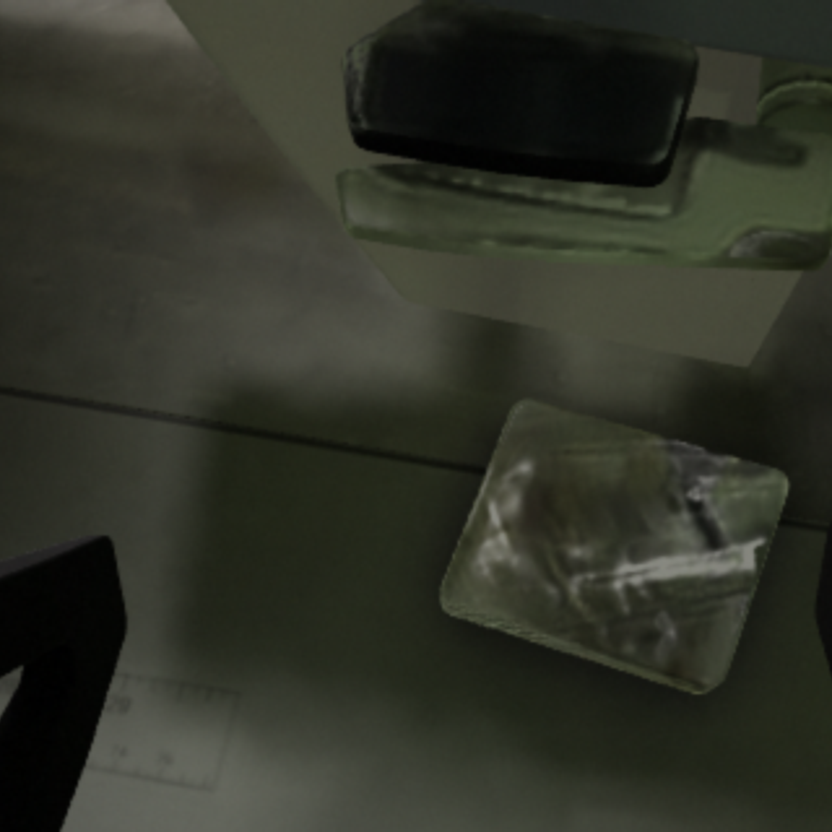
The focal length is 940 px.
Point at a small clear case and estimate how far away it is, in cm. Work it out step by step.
Pixel: (643, 581)
Endpoints: (475, 497), (756, 588)
Apparent span = √((756 − 475)² + (588 − 497)²) = 295 px
Real span ≈ 6.5 cm
Distance from the camera = focal length × real span / apparent span = 940 × 6.5 / 295 = 20.7 cm
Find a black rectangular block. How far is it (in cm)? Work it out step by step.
Pixel: (630, 183)
Endpoints: (581, 262), (607, 26)
Apparent span = √((607 − 581)² + (262 − 26)²) = 237 px
Real span ≈ 3.4 cm
Distance from the camera = focal length × real span / apparent span = 940 × 3.4 / 237 = 13.5 cm
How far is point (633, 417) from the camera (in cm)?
23.5
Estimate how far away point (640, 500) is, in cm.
21.3
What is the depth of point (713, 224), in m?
0.127
